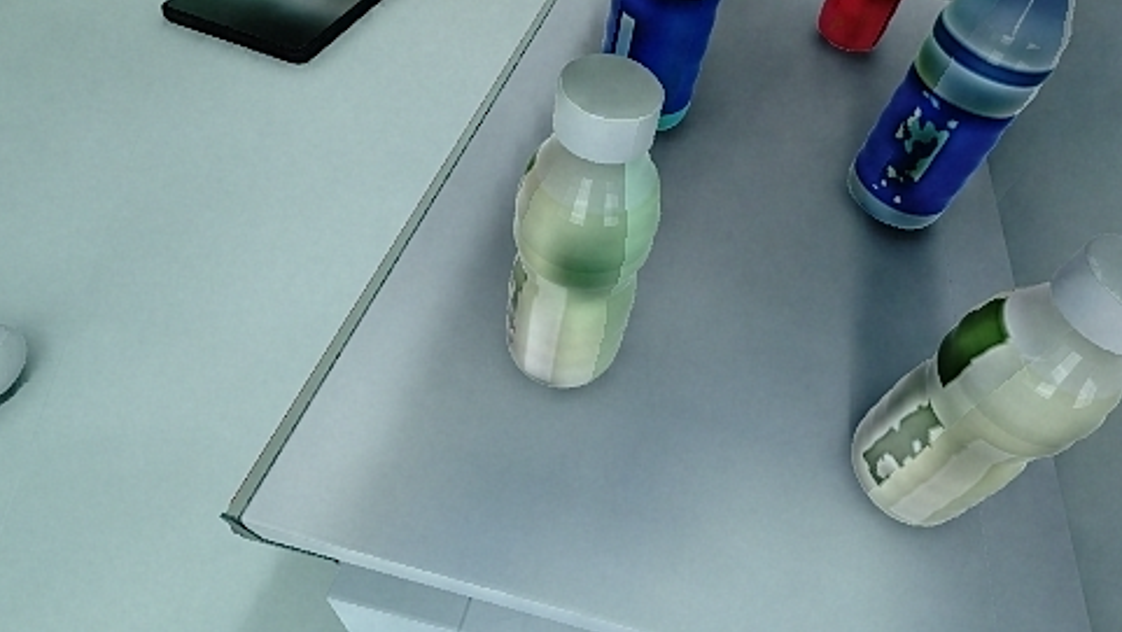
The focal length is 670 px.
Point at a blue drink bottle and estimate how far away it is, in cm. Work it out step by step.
Location: (990, 50)
Endpoints: (931, 30), (1028, 103)
Size in the image = sqrt((1028 - 931)^2 + (103 - 30)^2) = 121 px
Physical size: about 7.1 cm
Distance from the camera = focal length * physical size / size in the image = 670 * 7.1 / 121 = 39.3 cm
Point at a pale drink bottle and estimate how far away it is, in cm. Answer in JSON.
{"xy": [1029, 367], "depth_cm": 24.7}
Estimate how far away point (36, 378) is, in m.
0.457
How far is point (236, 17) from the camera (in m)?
0.717
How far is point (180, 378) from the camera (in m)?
0.476
